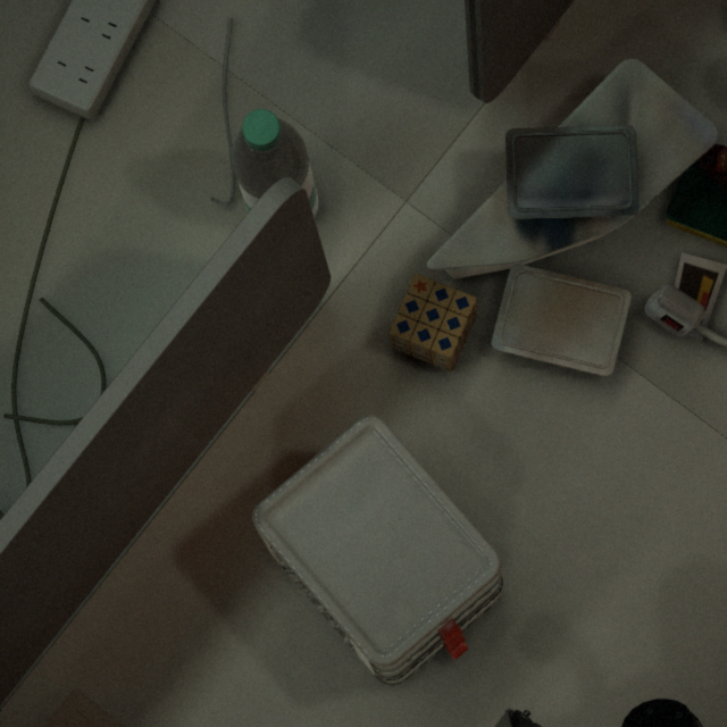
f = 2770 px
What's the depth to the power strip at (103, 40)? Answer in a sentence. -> The power strip at (103, 40) sits 2.44 m from the camera.
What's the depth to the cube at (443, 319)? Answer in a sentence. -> The cube at (443, 319) sits 2.34 m from the camera.
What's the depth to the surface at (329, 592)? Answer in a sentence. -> The surface at (329, 592) sits 2.20 m from the camera.
